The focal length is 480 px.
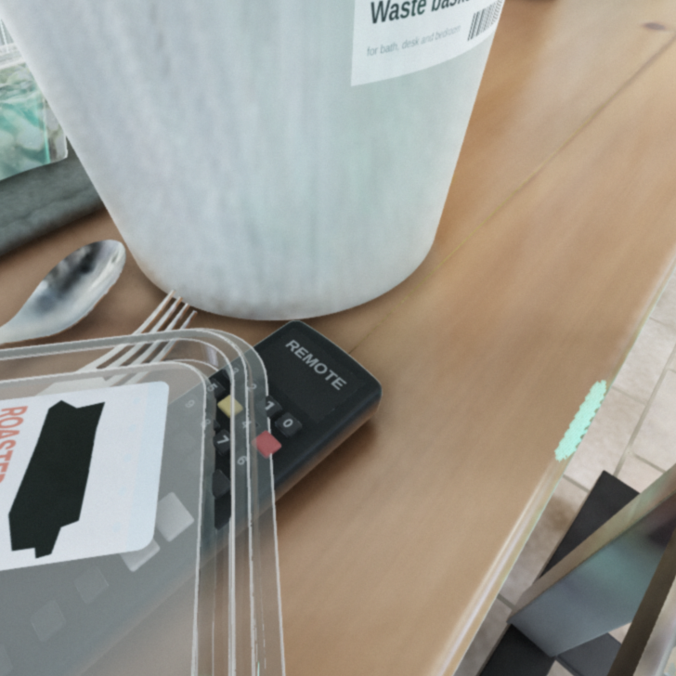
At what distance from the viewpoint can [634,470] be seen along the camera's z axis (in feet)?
3.58

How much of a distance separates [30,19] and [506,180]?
0.23 metres

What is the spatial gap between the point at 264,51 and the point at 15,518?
0.430 ft

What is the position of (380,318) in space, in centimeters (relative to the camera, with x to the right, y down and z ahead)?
(1.8, -0.8, 20.3)

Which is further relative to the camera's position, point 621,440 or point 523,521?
point 621,440

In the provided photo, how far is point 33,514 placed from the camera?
0.12m

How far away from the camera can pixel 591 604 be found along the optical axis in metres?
0.57

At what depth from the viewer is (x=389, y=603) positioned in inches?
5.22

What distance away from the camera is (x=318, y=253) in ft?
0.57

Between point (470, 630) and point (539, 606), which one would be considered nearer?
point (470, 630)

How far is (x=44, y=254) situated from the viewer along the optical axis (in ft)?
0.77

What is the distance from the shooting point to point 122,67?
12.2cm

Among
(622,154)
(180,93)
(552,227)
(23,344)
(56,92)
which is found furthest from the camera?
(622,154)

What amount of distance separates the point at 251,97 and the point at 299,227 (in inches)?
1.79

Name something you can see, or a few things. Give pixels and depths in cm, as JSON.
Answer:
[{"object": "metal spoon", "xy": [101, 265], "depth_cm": 20.8}, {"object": "black remote control", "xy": [296, 359], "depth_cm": 16.2}]

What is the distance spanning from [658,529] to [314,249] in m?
0.43

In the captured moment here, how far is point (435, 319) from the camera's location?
202mm

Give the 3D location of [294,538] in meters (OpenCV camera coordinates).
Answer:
(-0.013, 0.059, 0.144)
